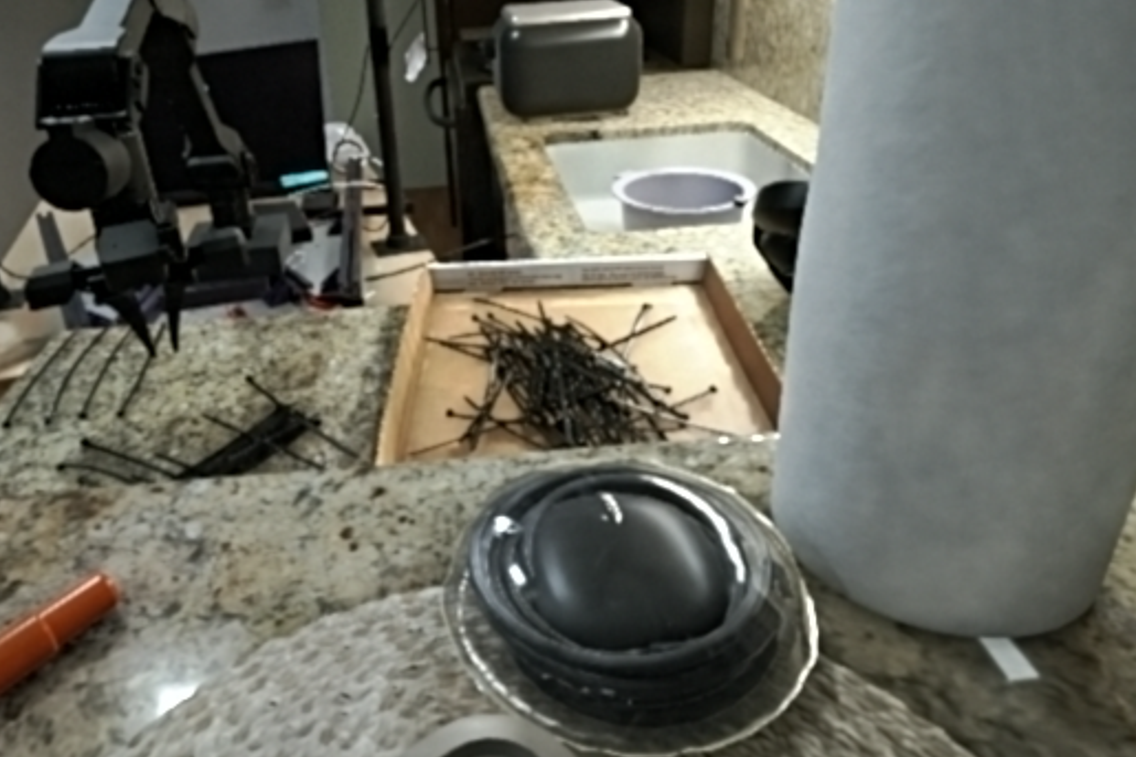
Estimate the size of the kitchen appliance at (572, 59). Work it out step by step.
Real size ≈ 29.4 cm
Edge pixels: (494, 65), (641, 54)
Size in pixels = √((641 − 494)² + (65 − 54)²) = 147 px
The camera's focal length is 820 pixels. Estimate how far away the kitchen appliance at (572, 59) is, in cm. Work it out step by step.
Distance from the camera = focal length × real size / size in pixels = 820 × 29.4 / 147 = 164.0 cm
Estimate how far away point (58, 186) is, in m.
0.62
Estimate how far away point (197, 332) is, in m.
0.93
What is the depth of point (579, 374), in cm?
76.4
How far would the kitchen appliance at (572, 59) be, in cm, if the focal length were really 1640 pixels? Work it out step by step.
Distance from the camera = focal length × real size / size in pixels = 1640 × 29.4 / 147 = 328.0 cm
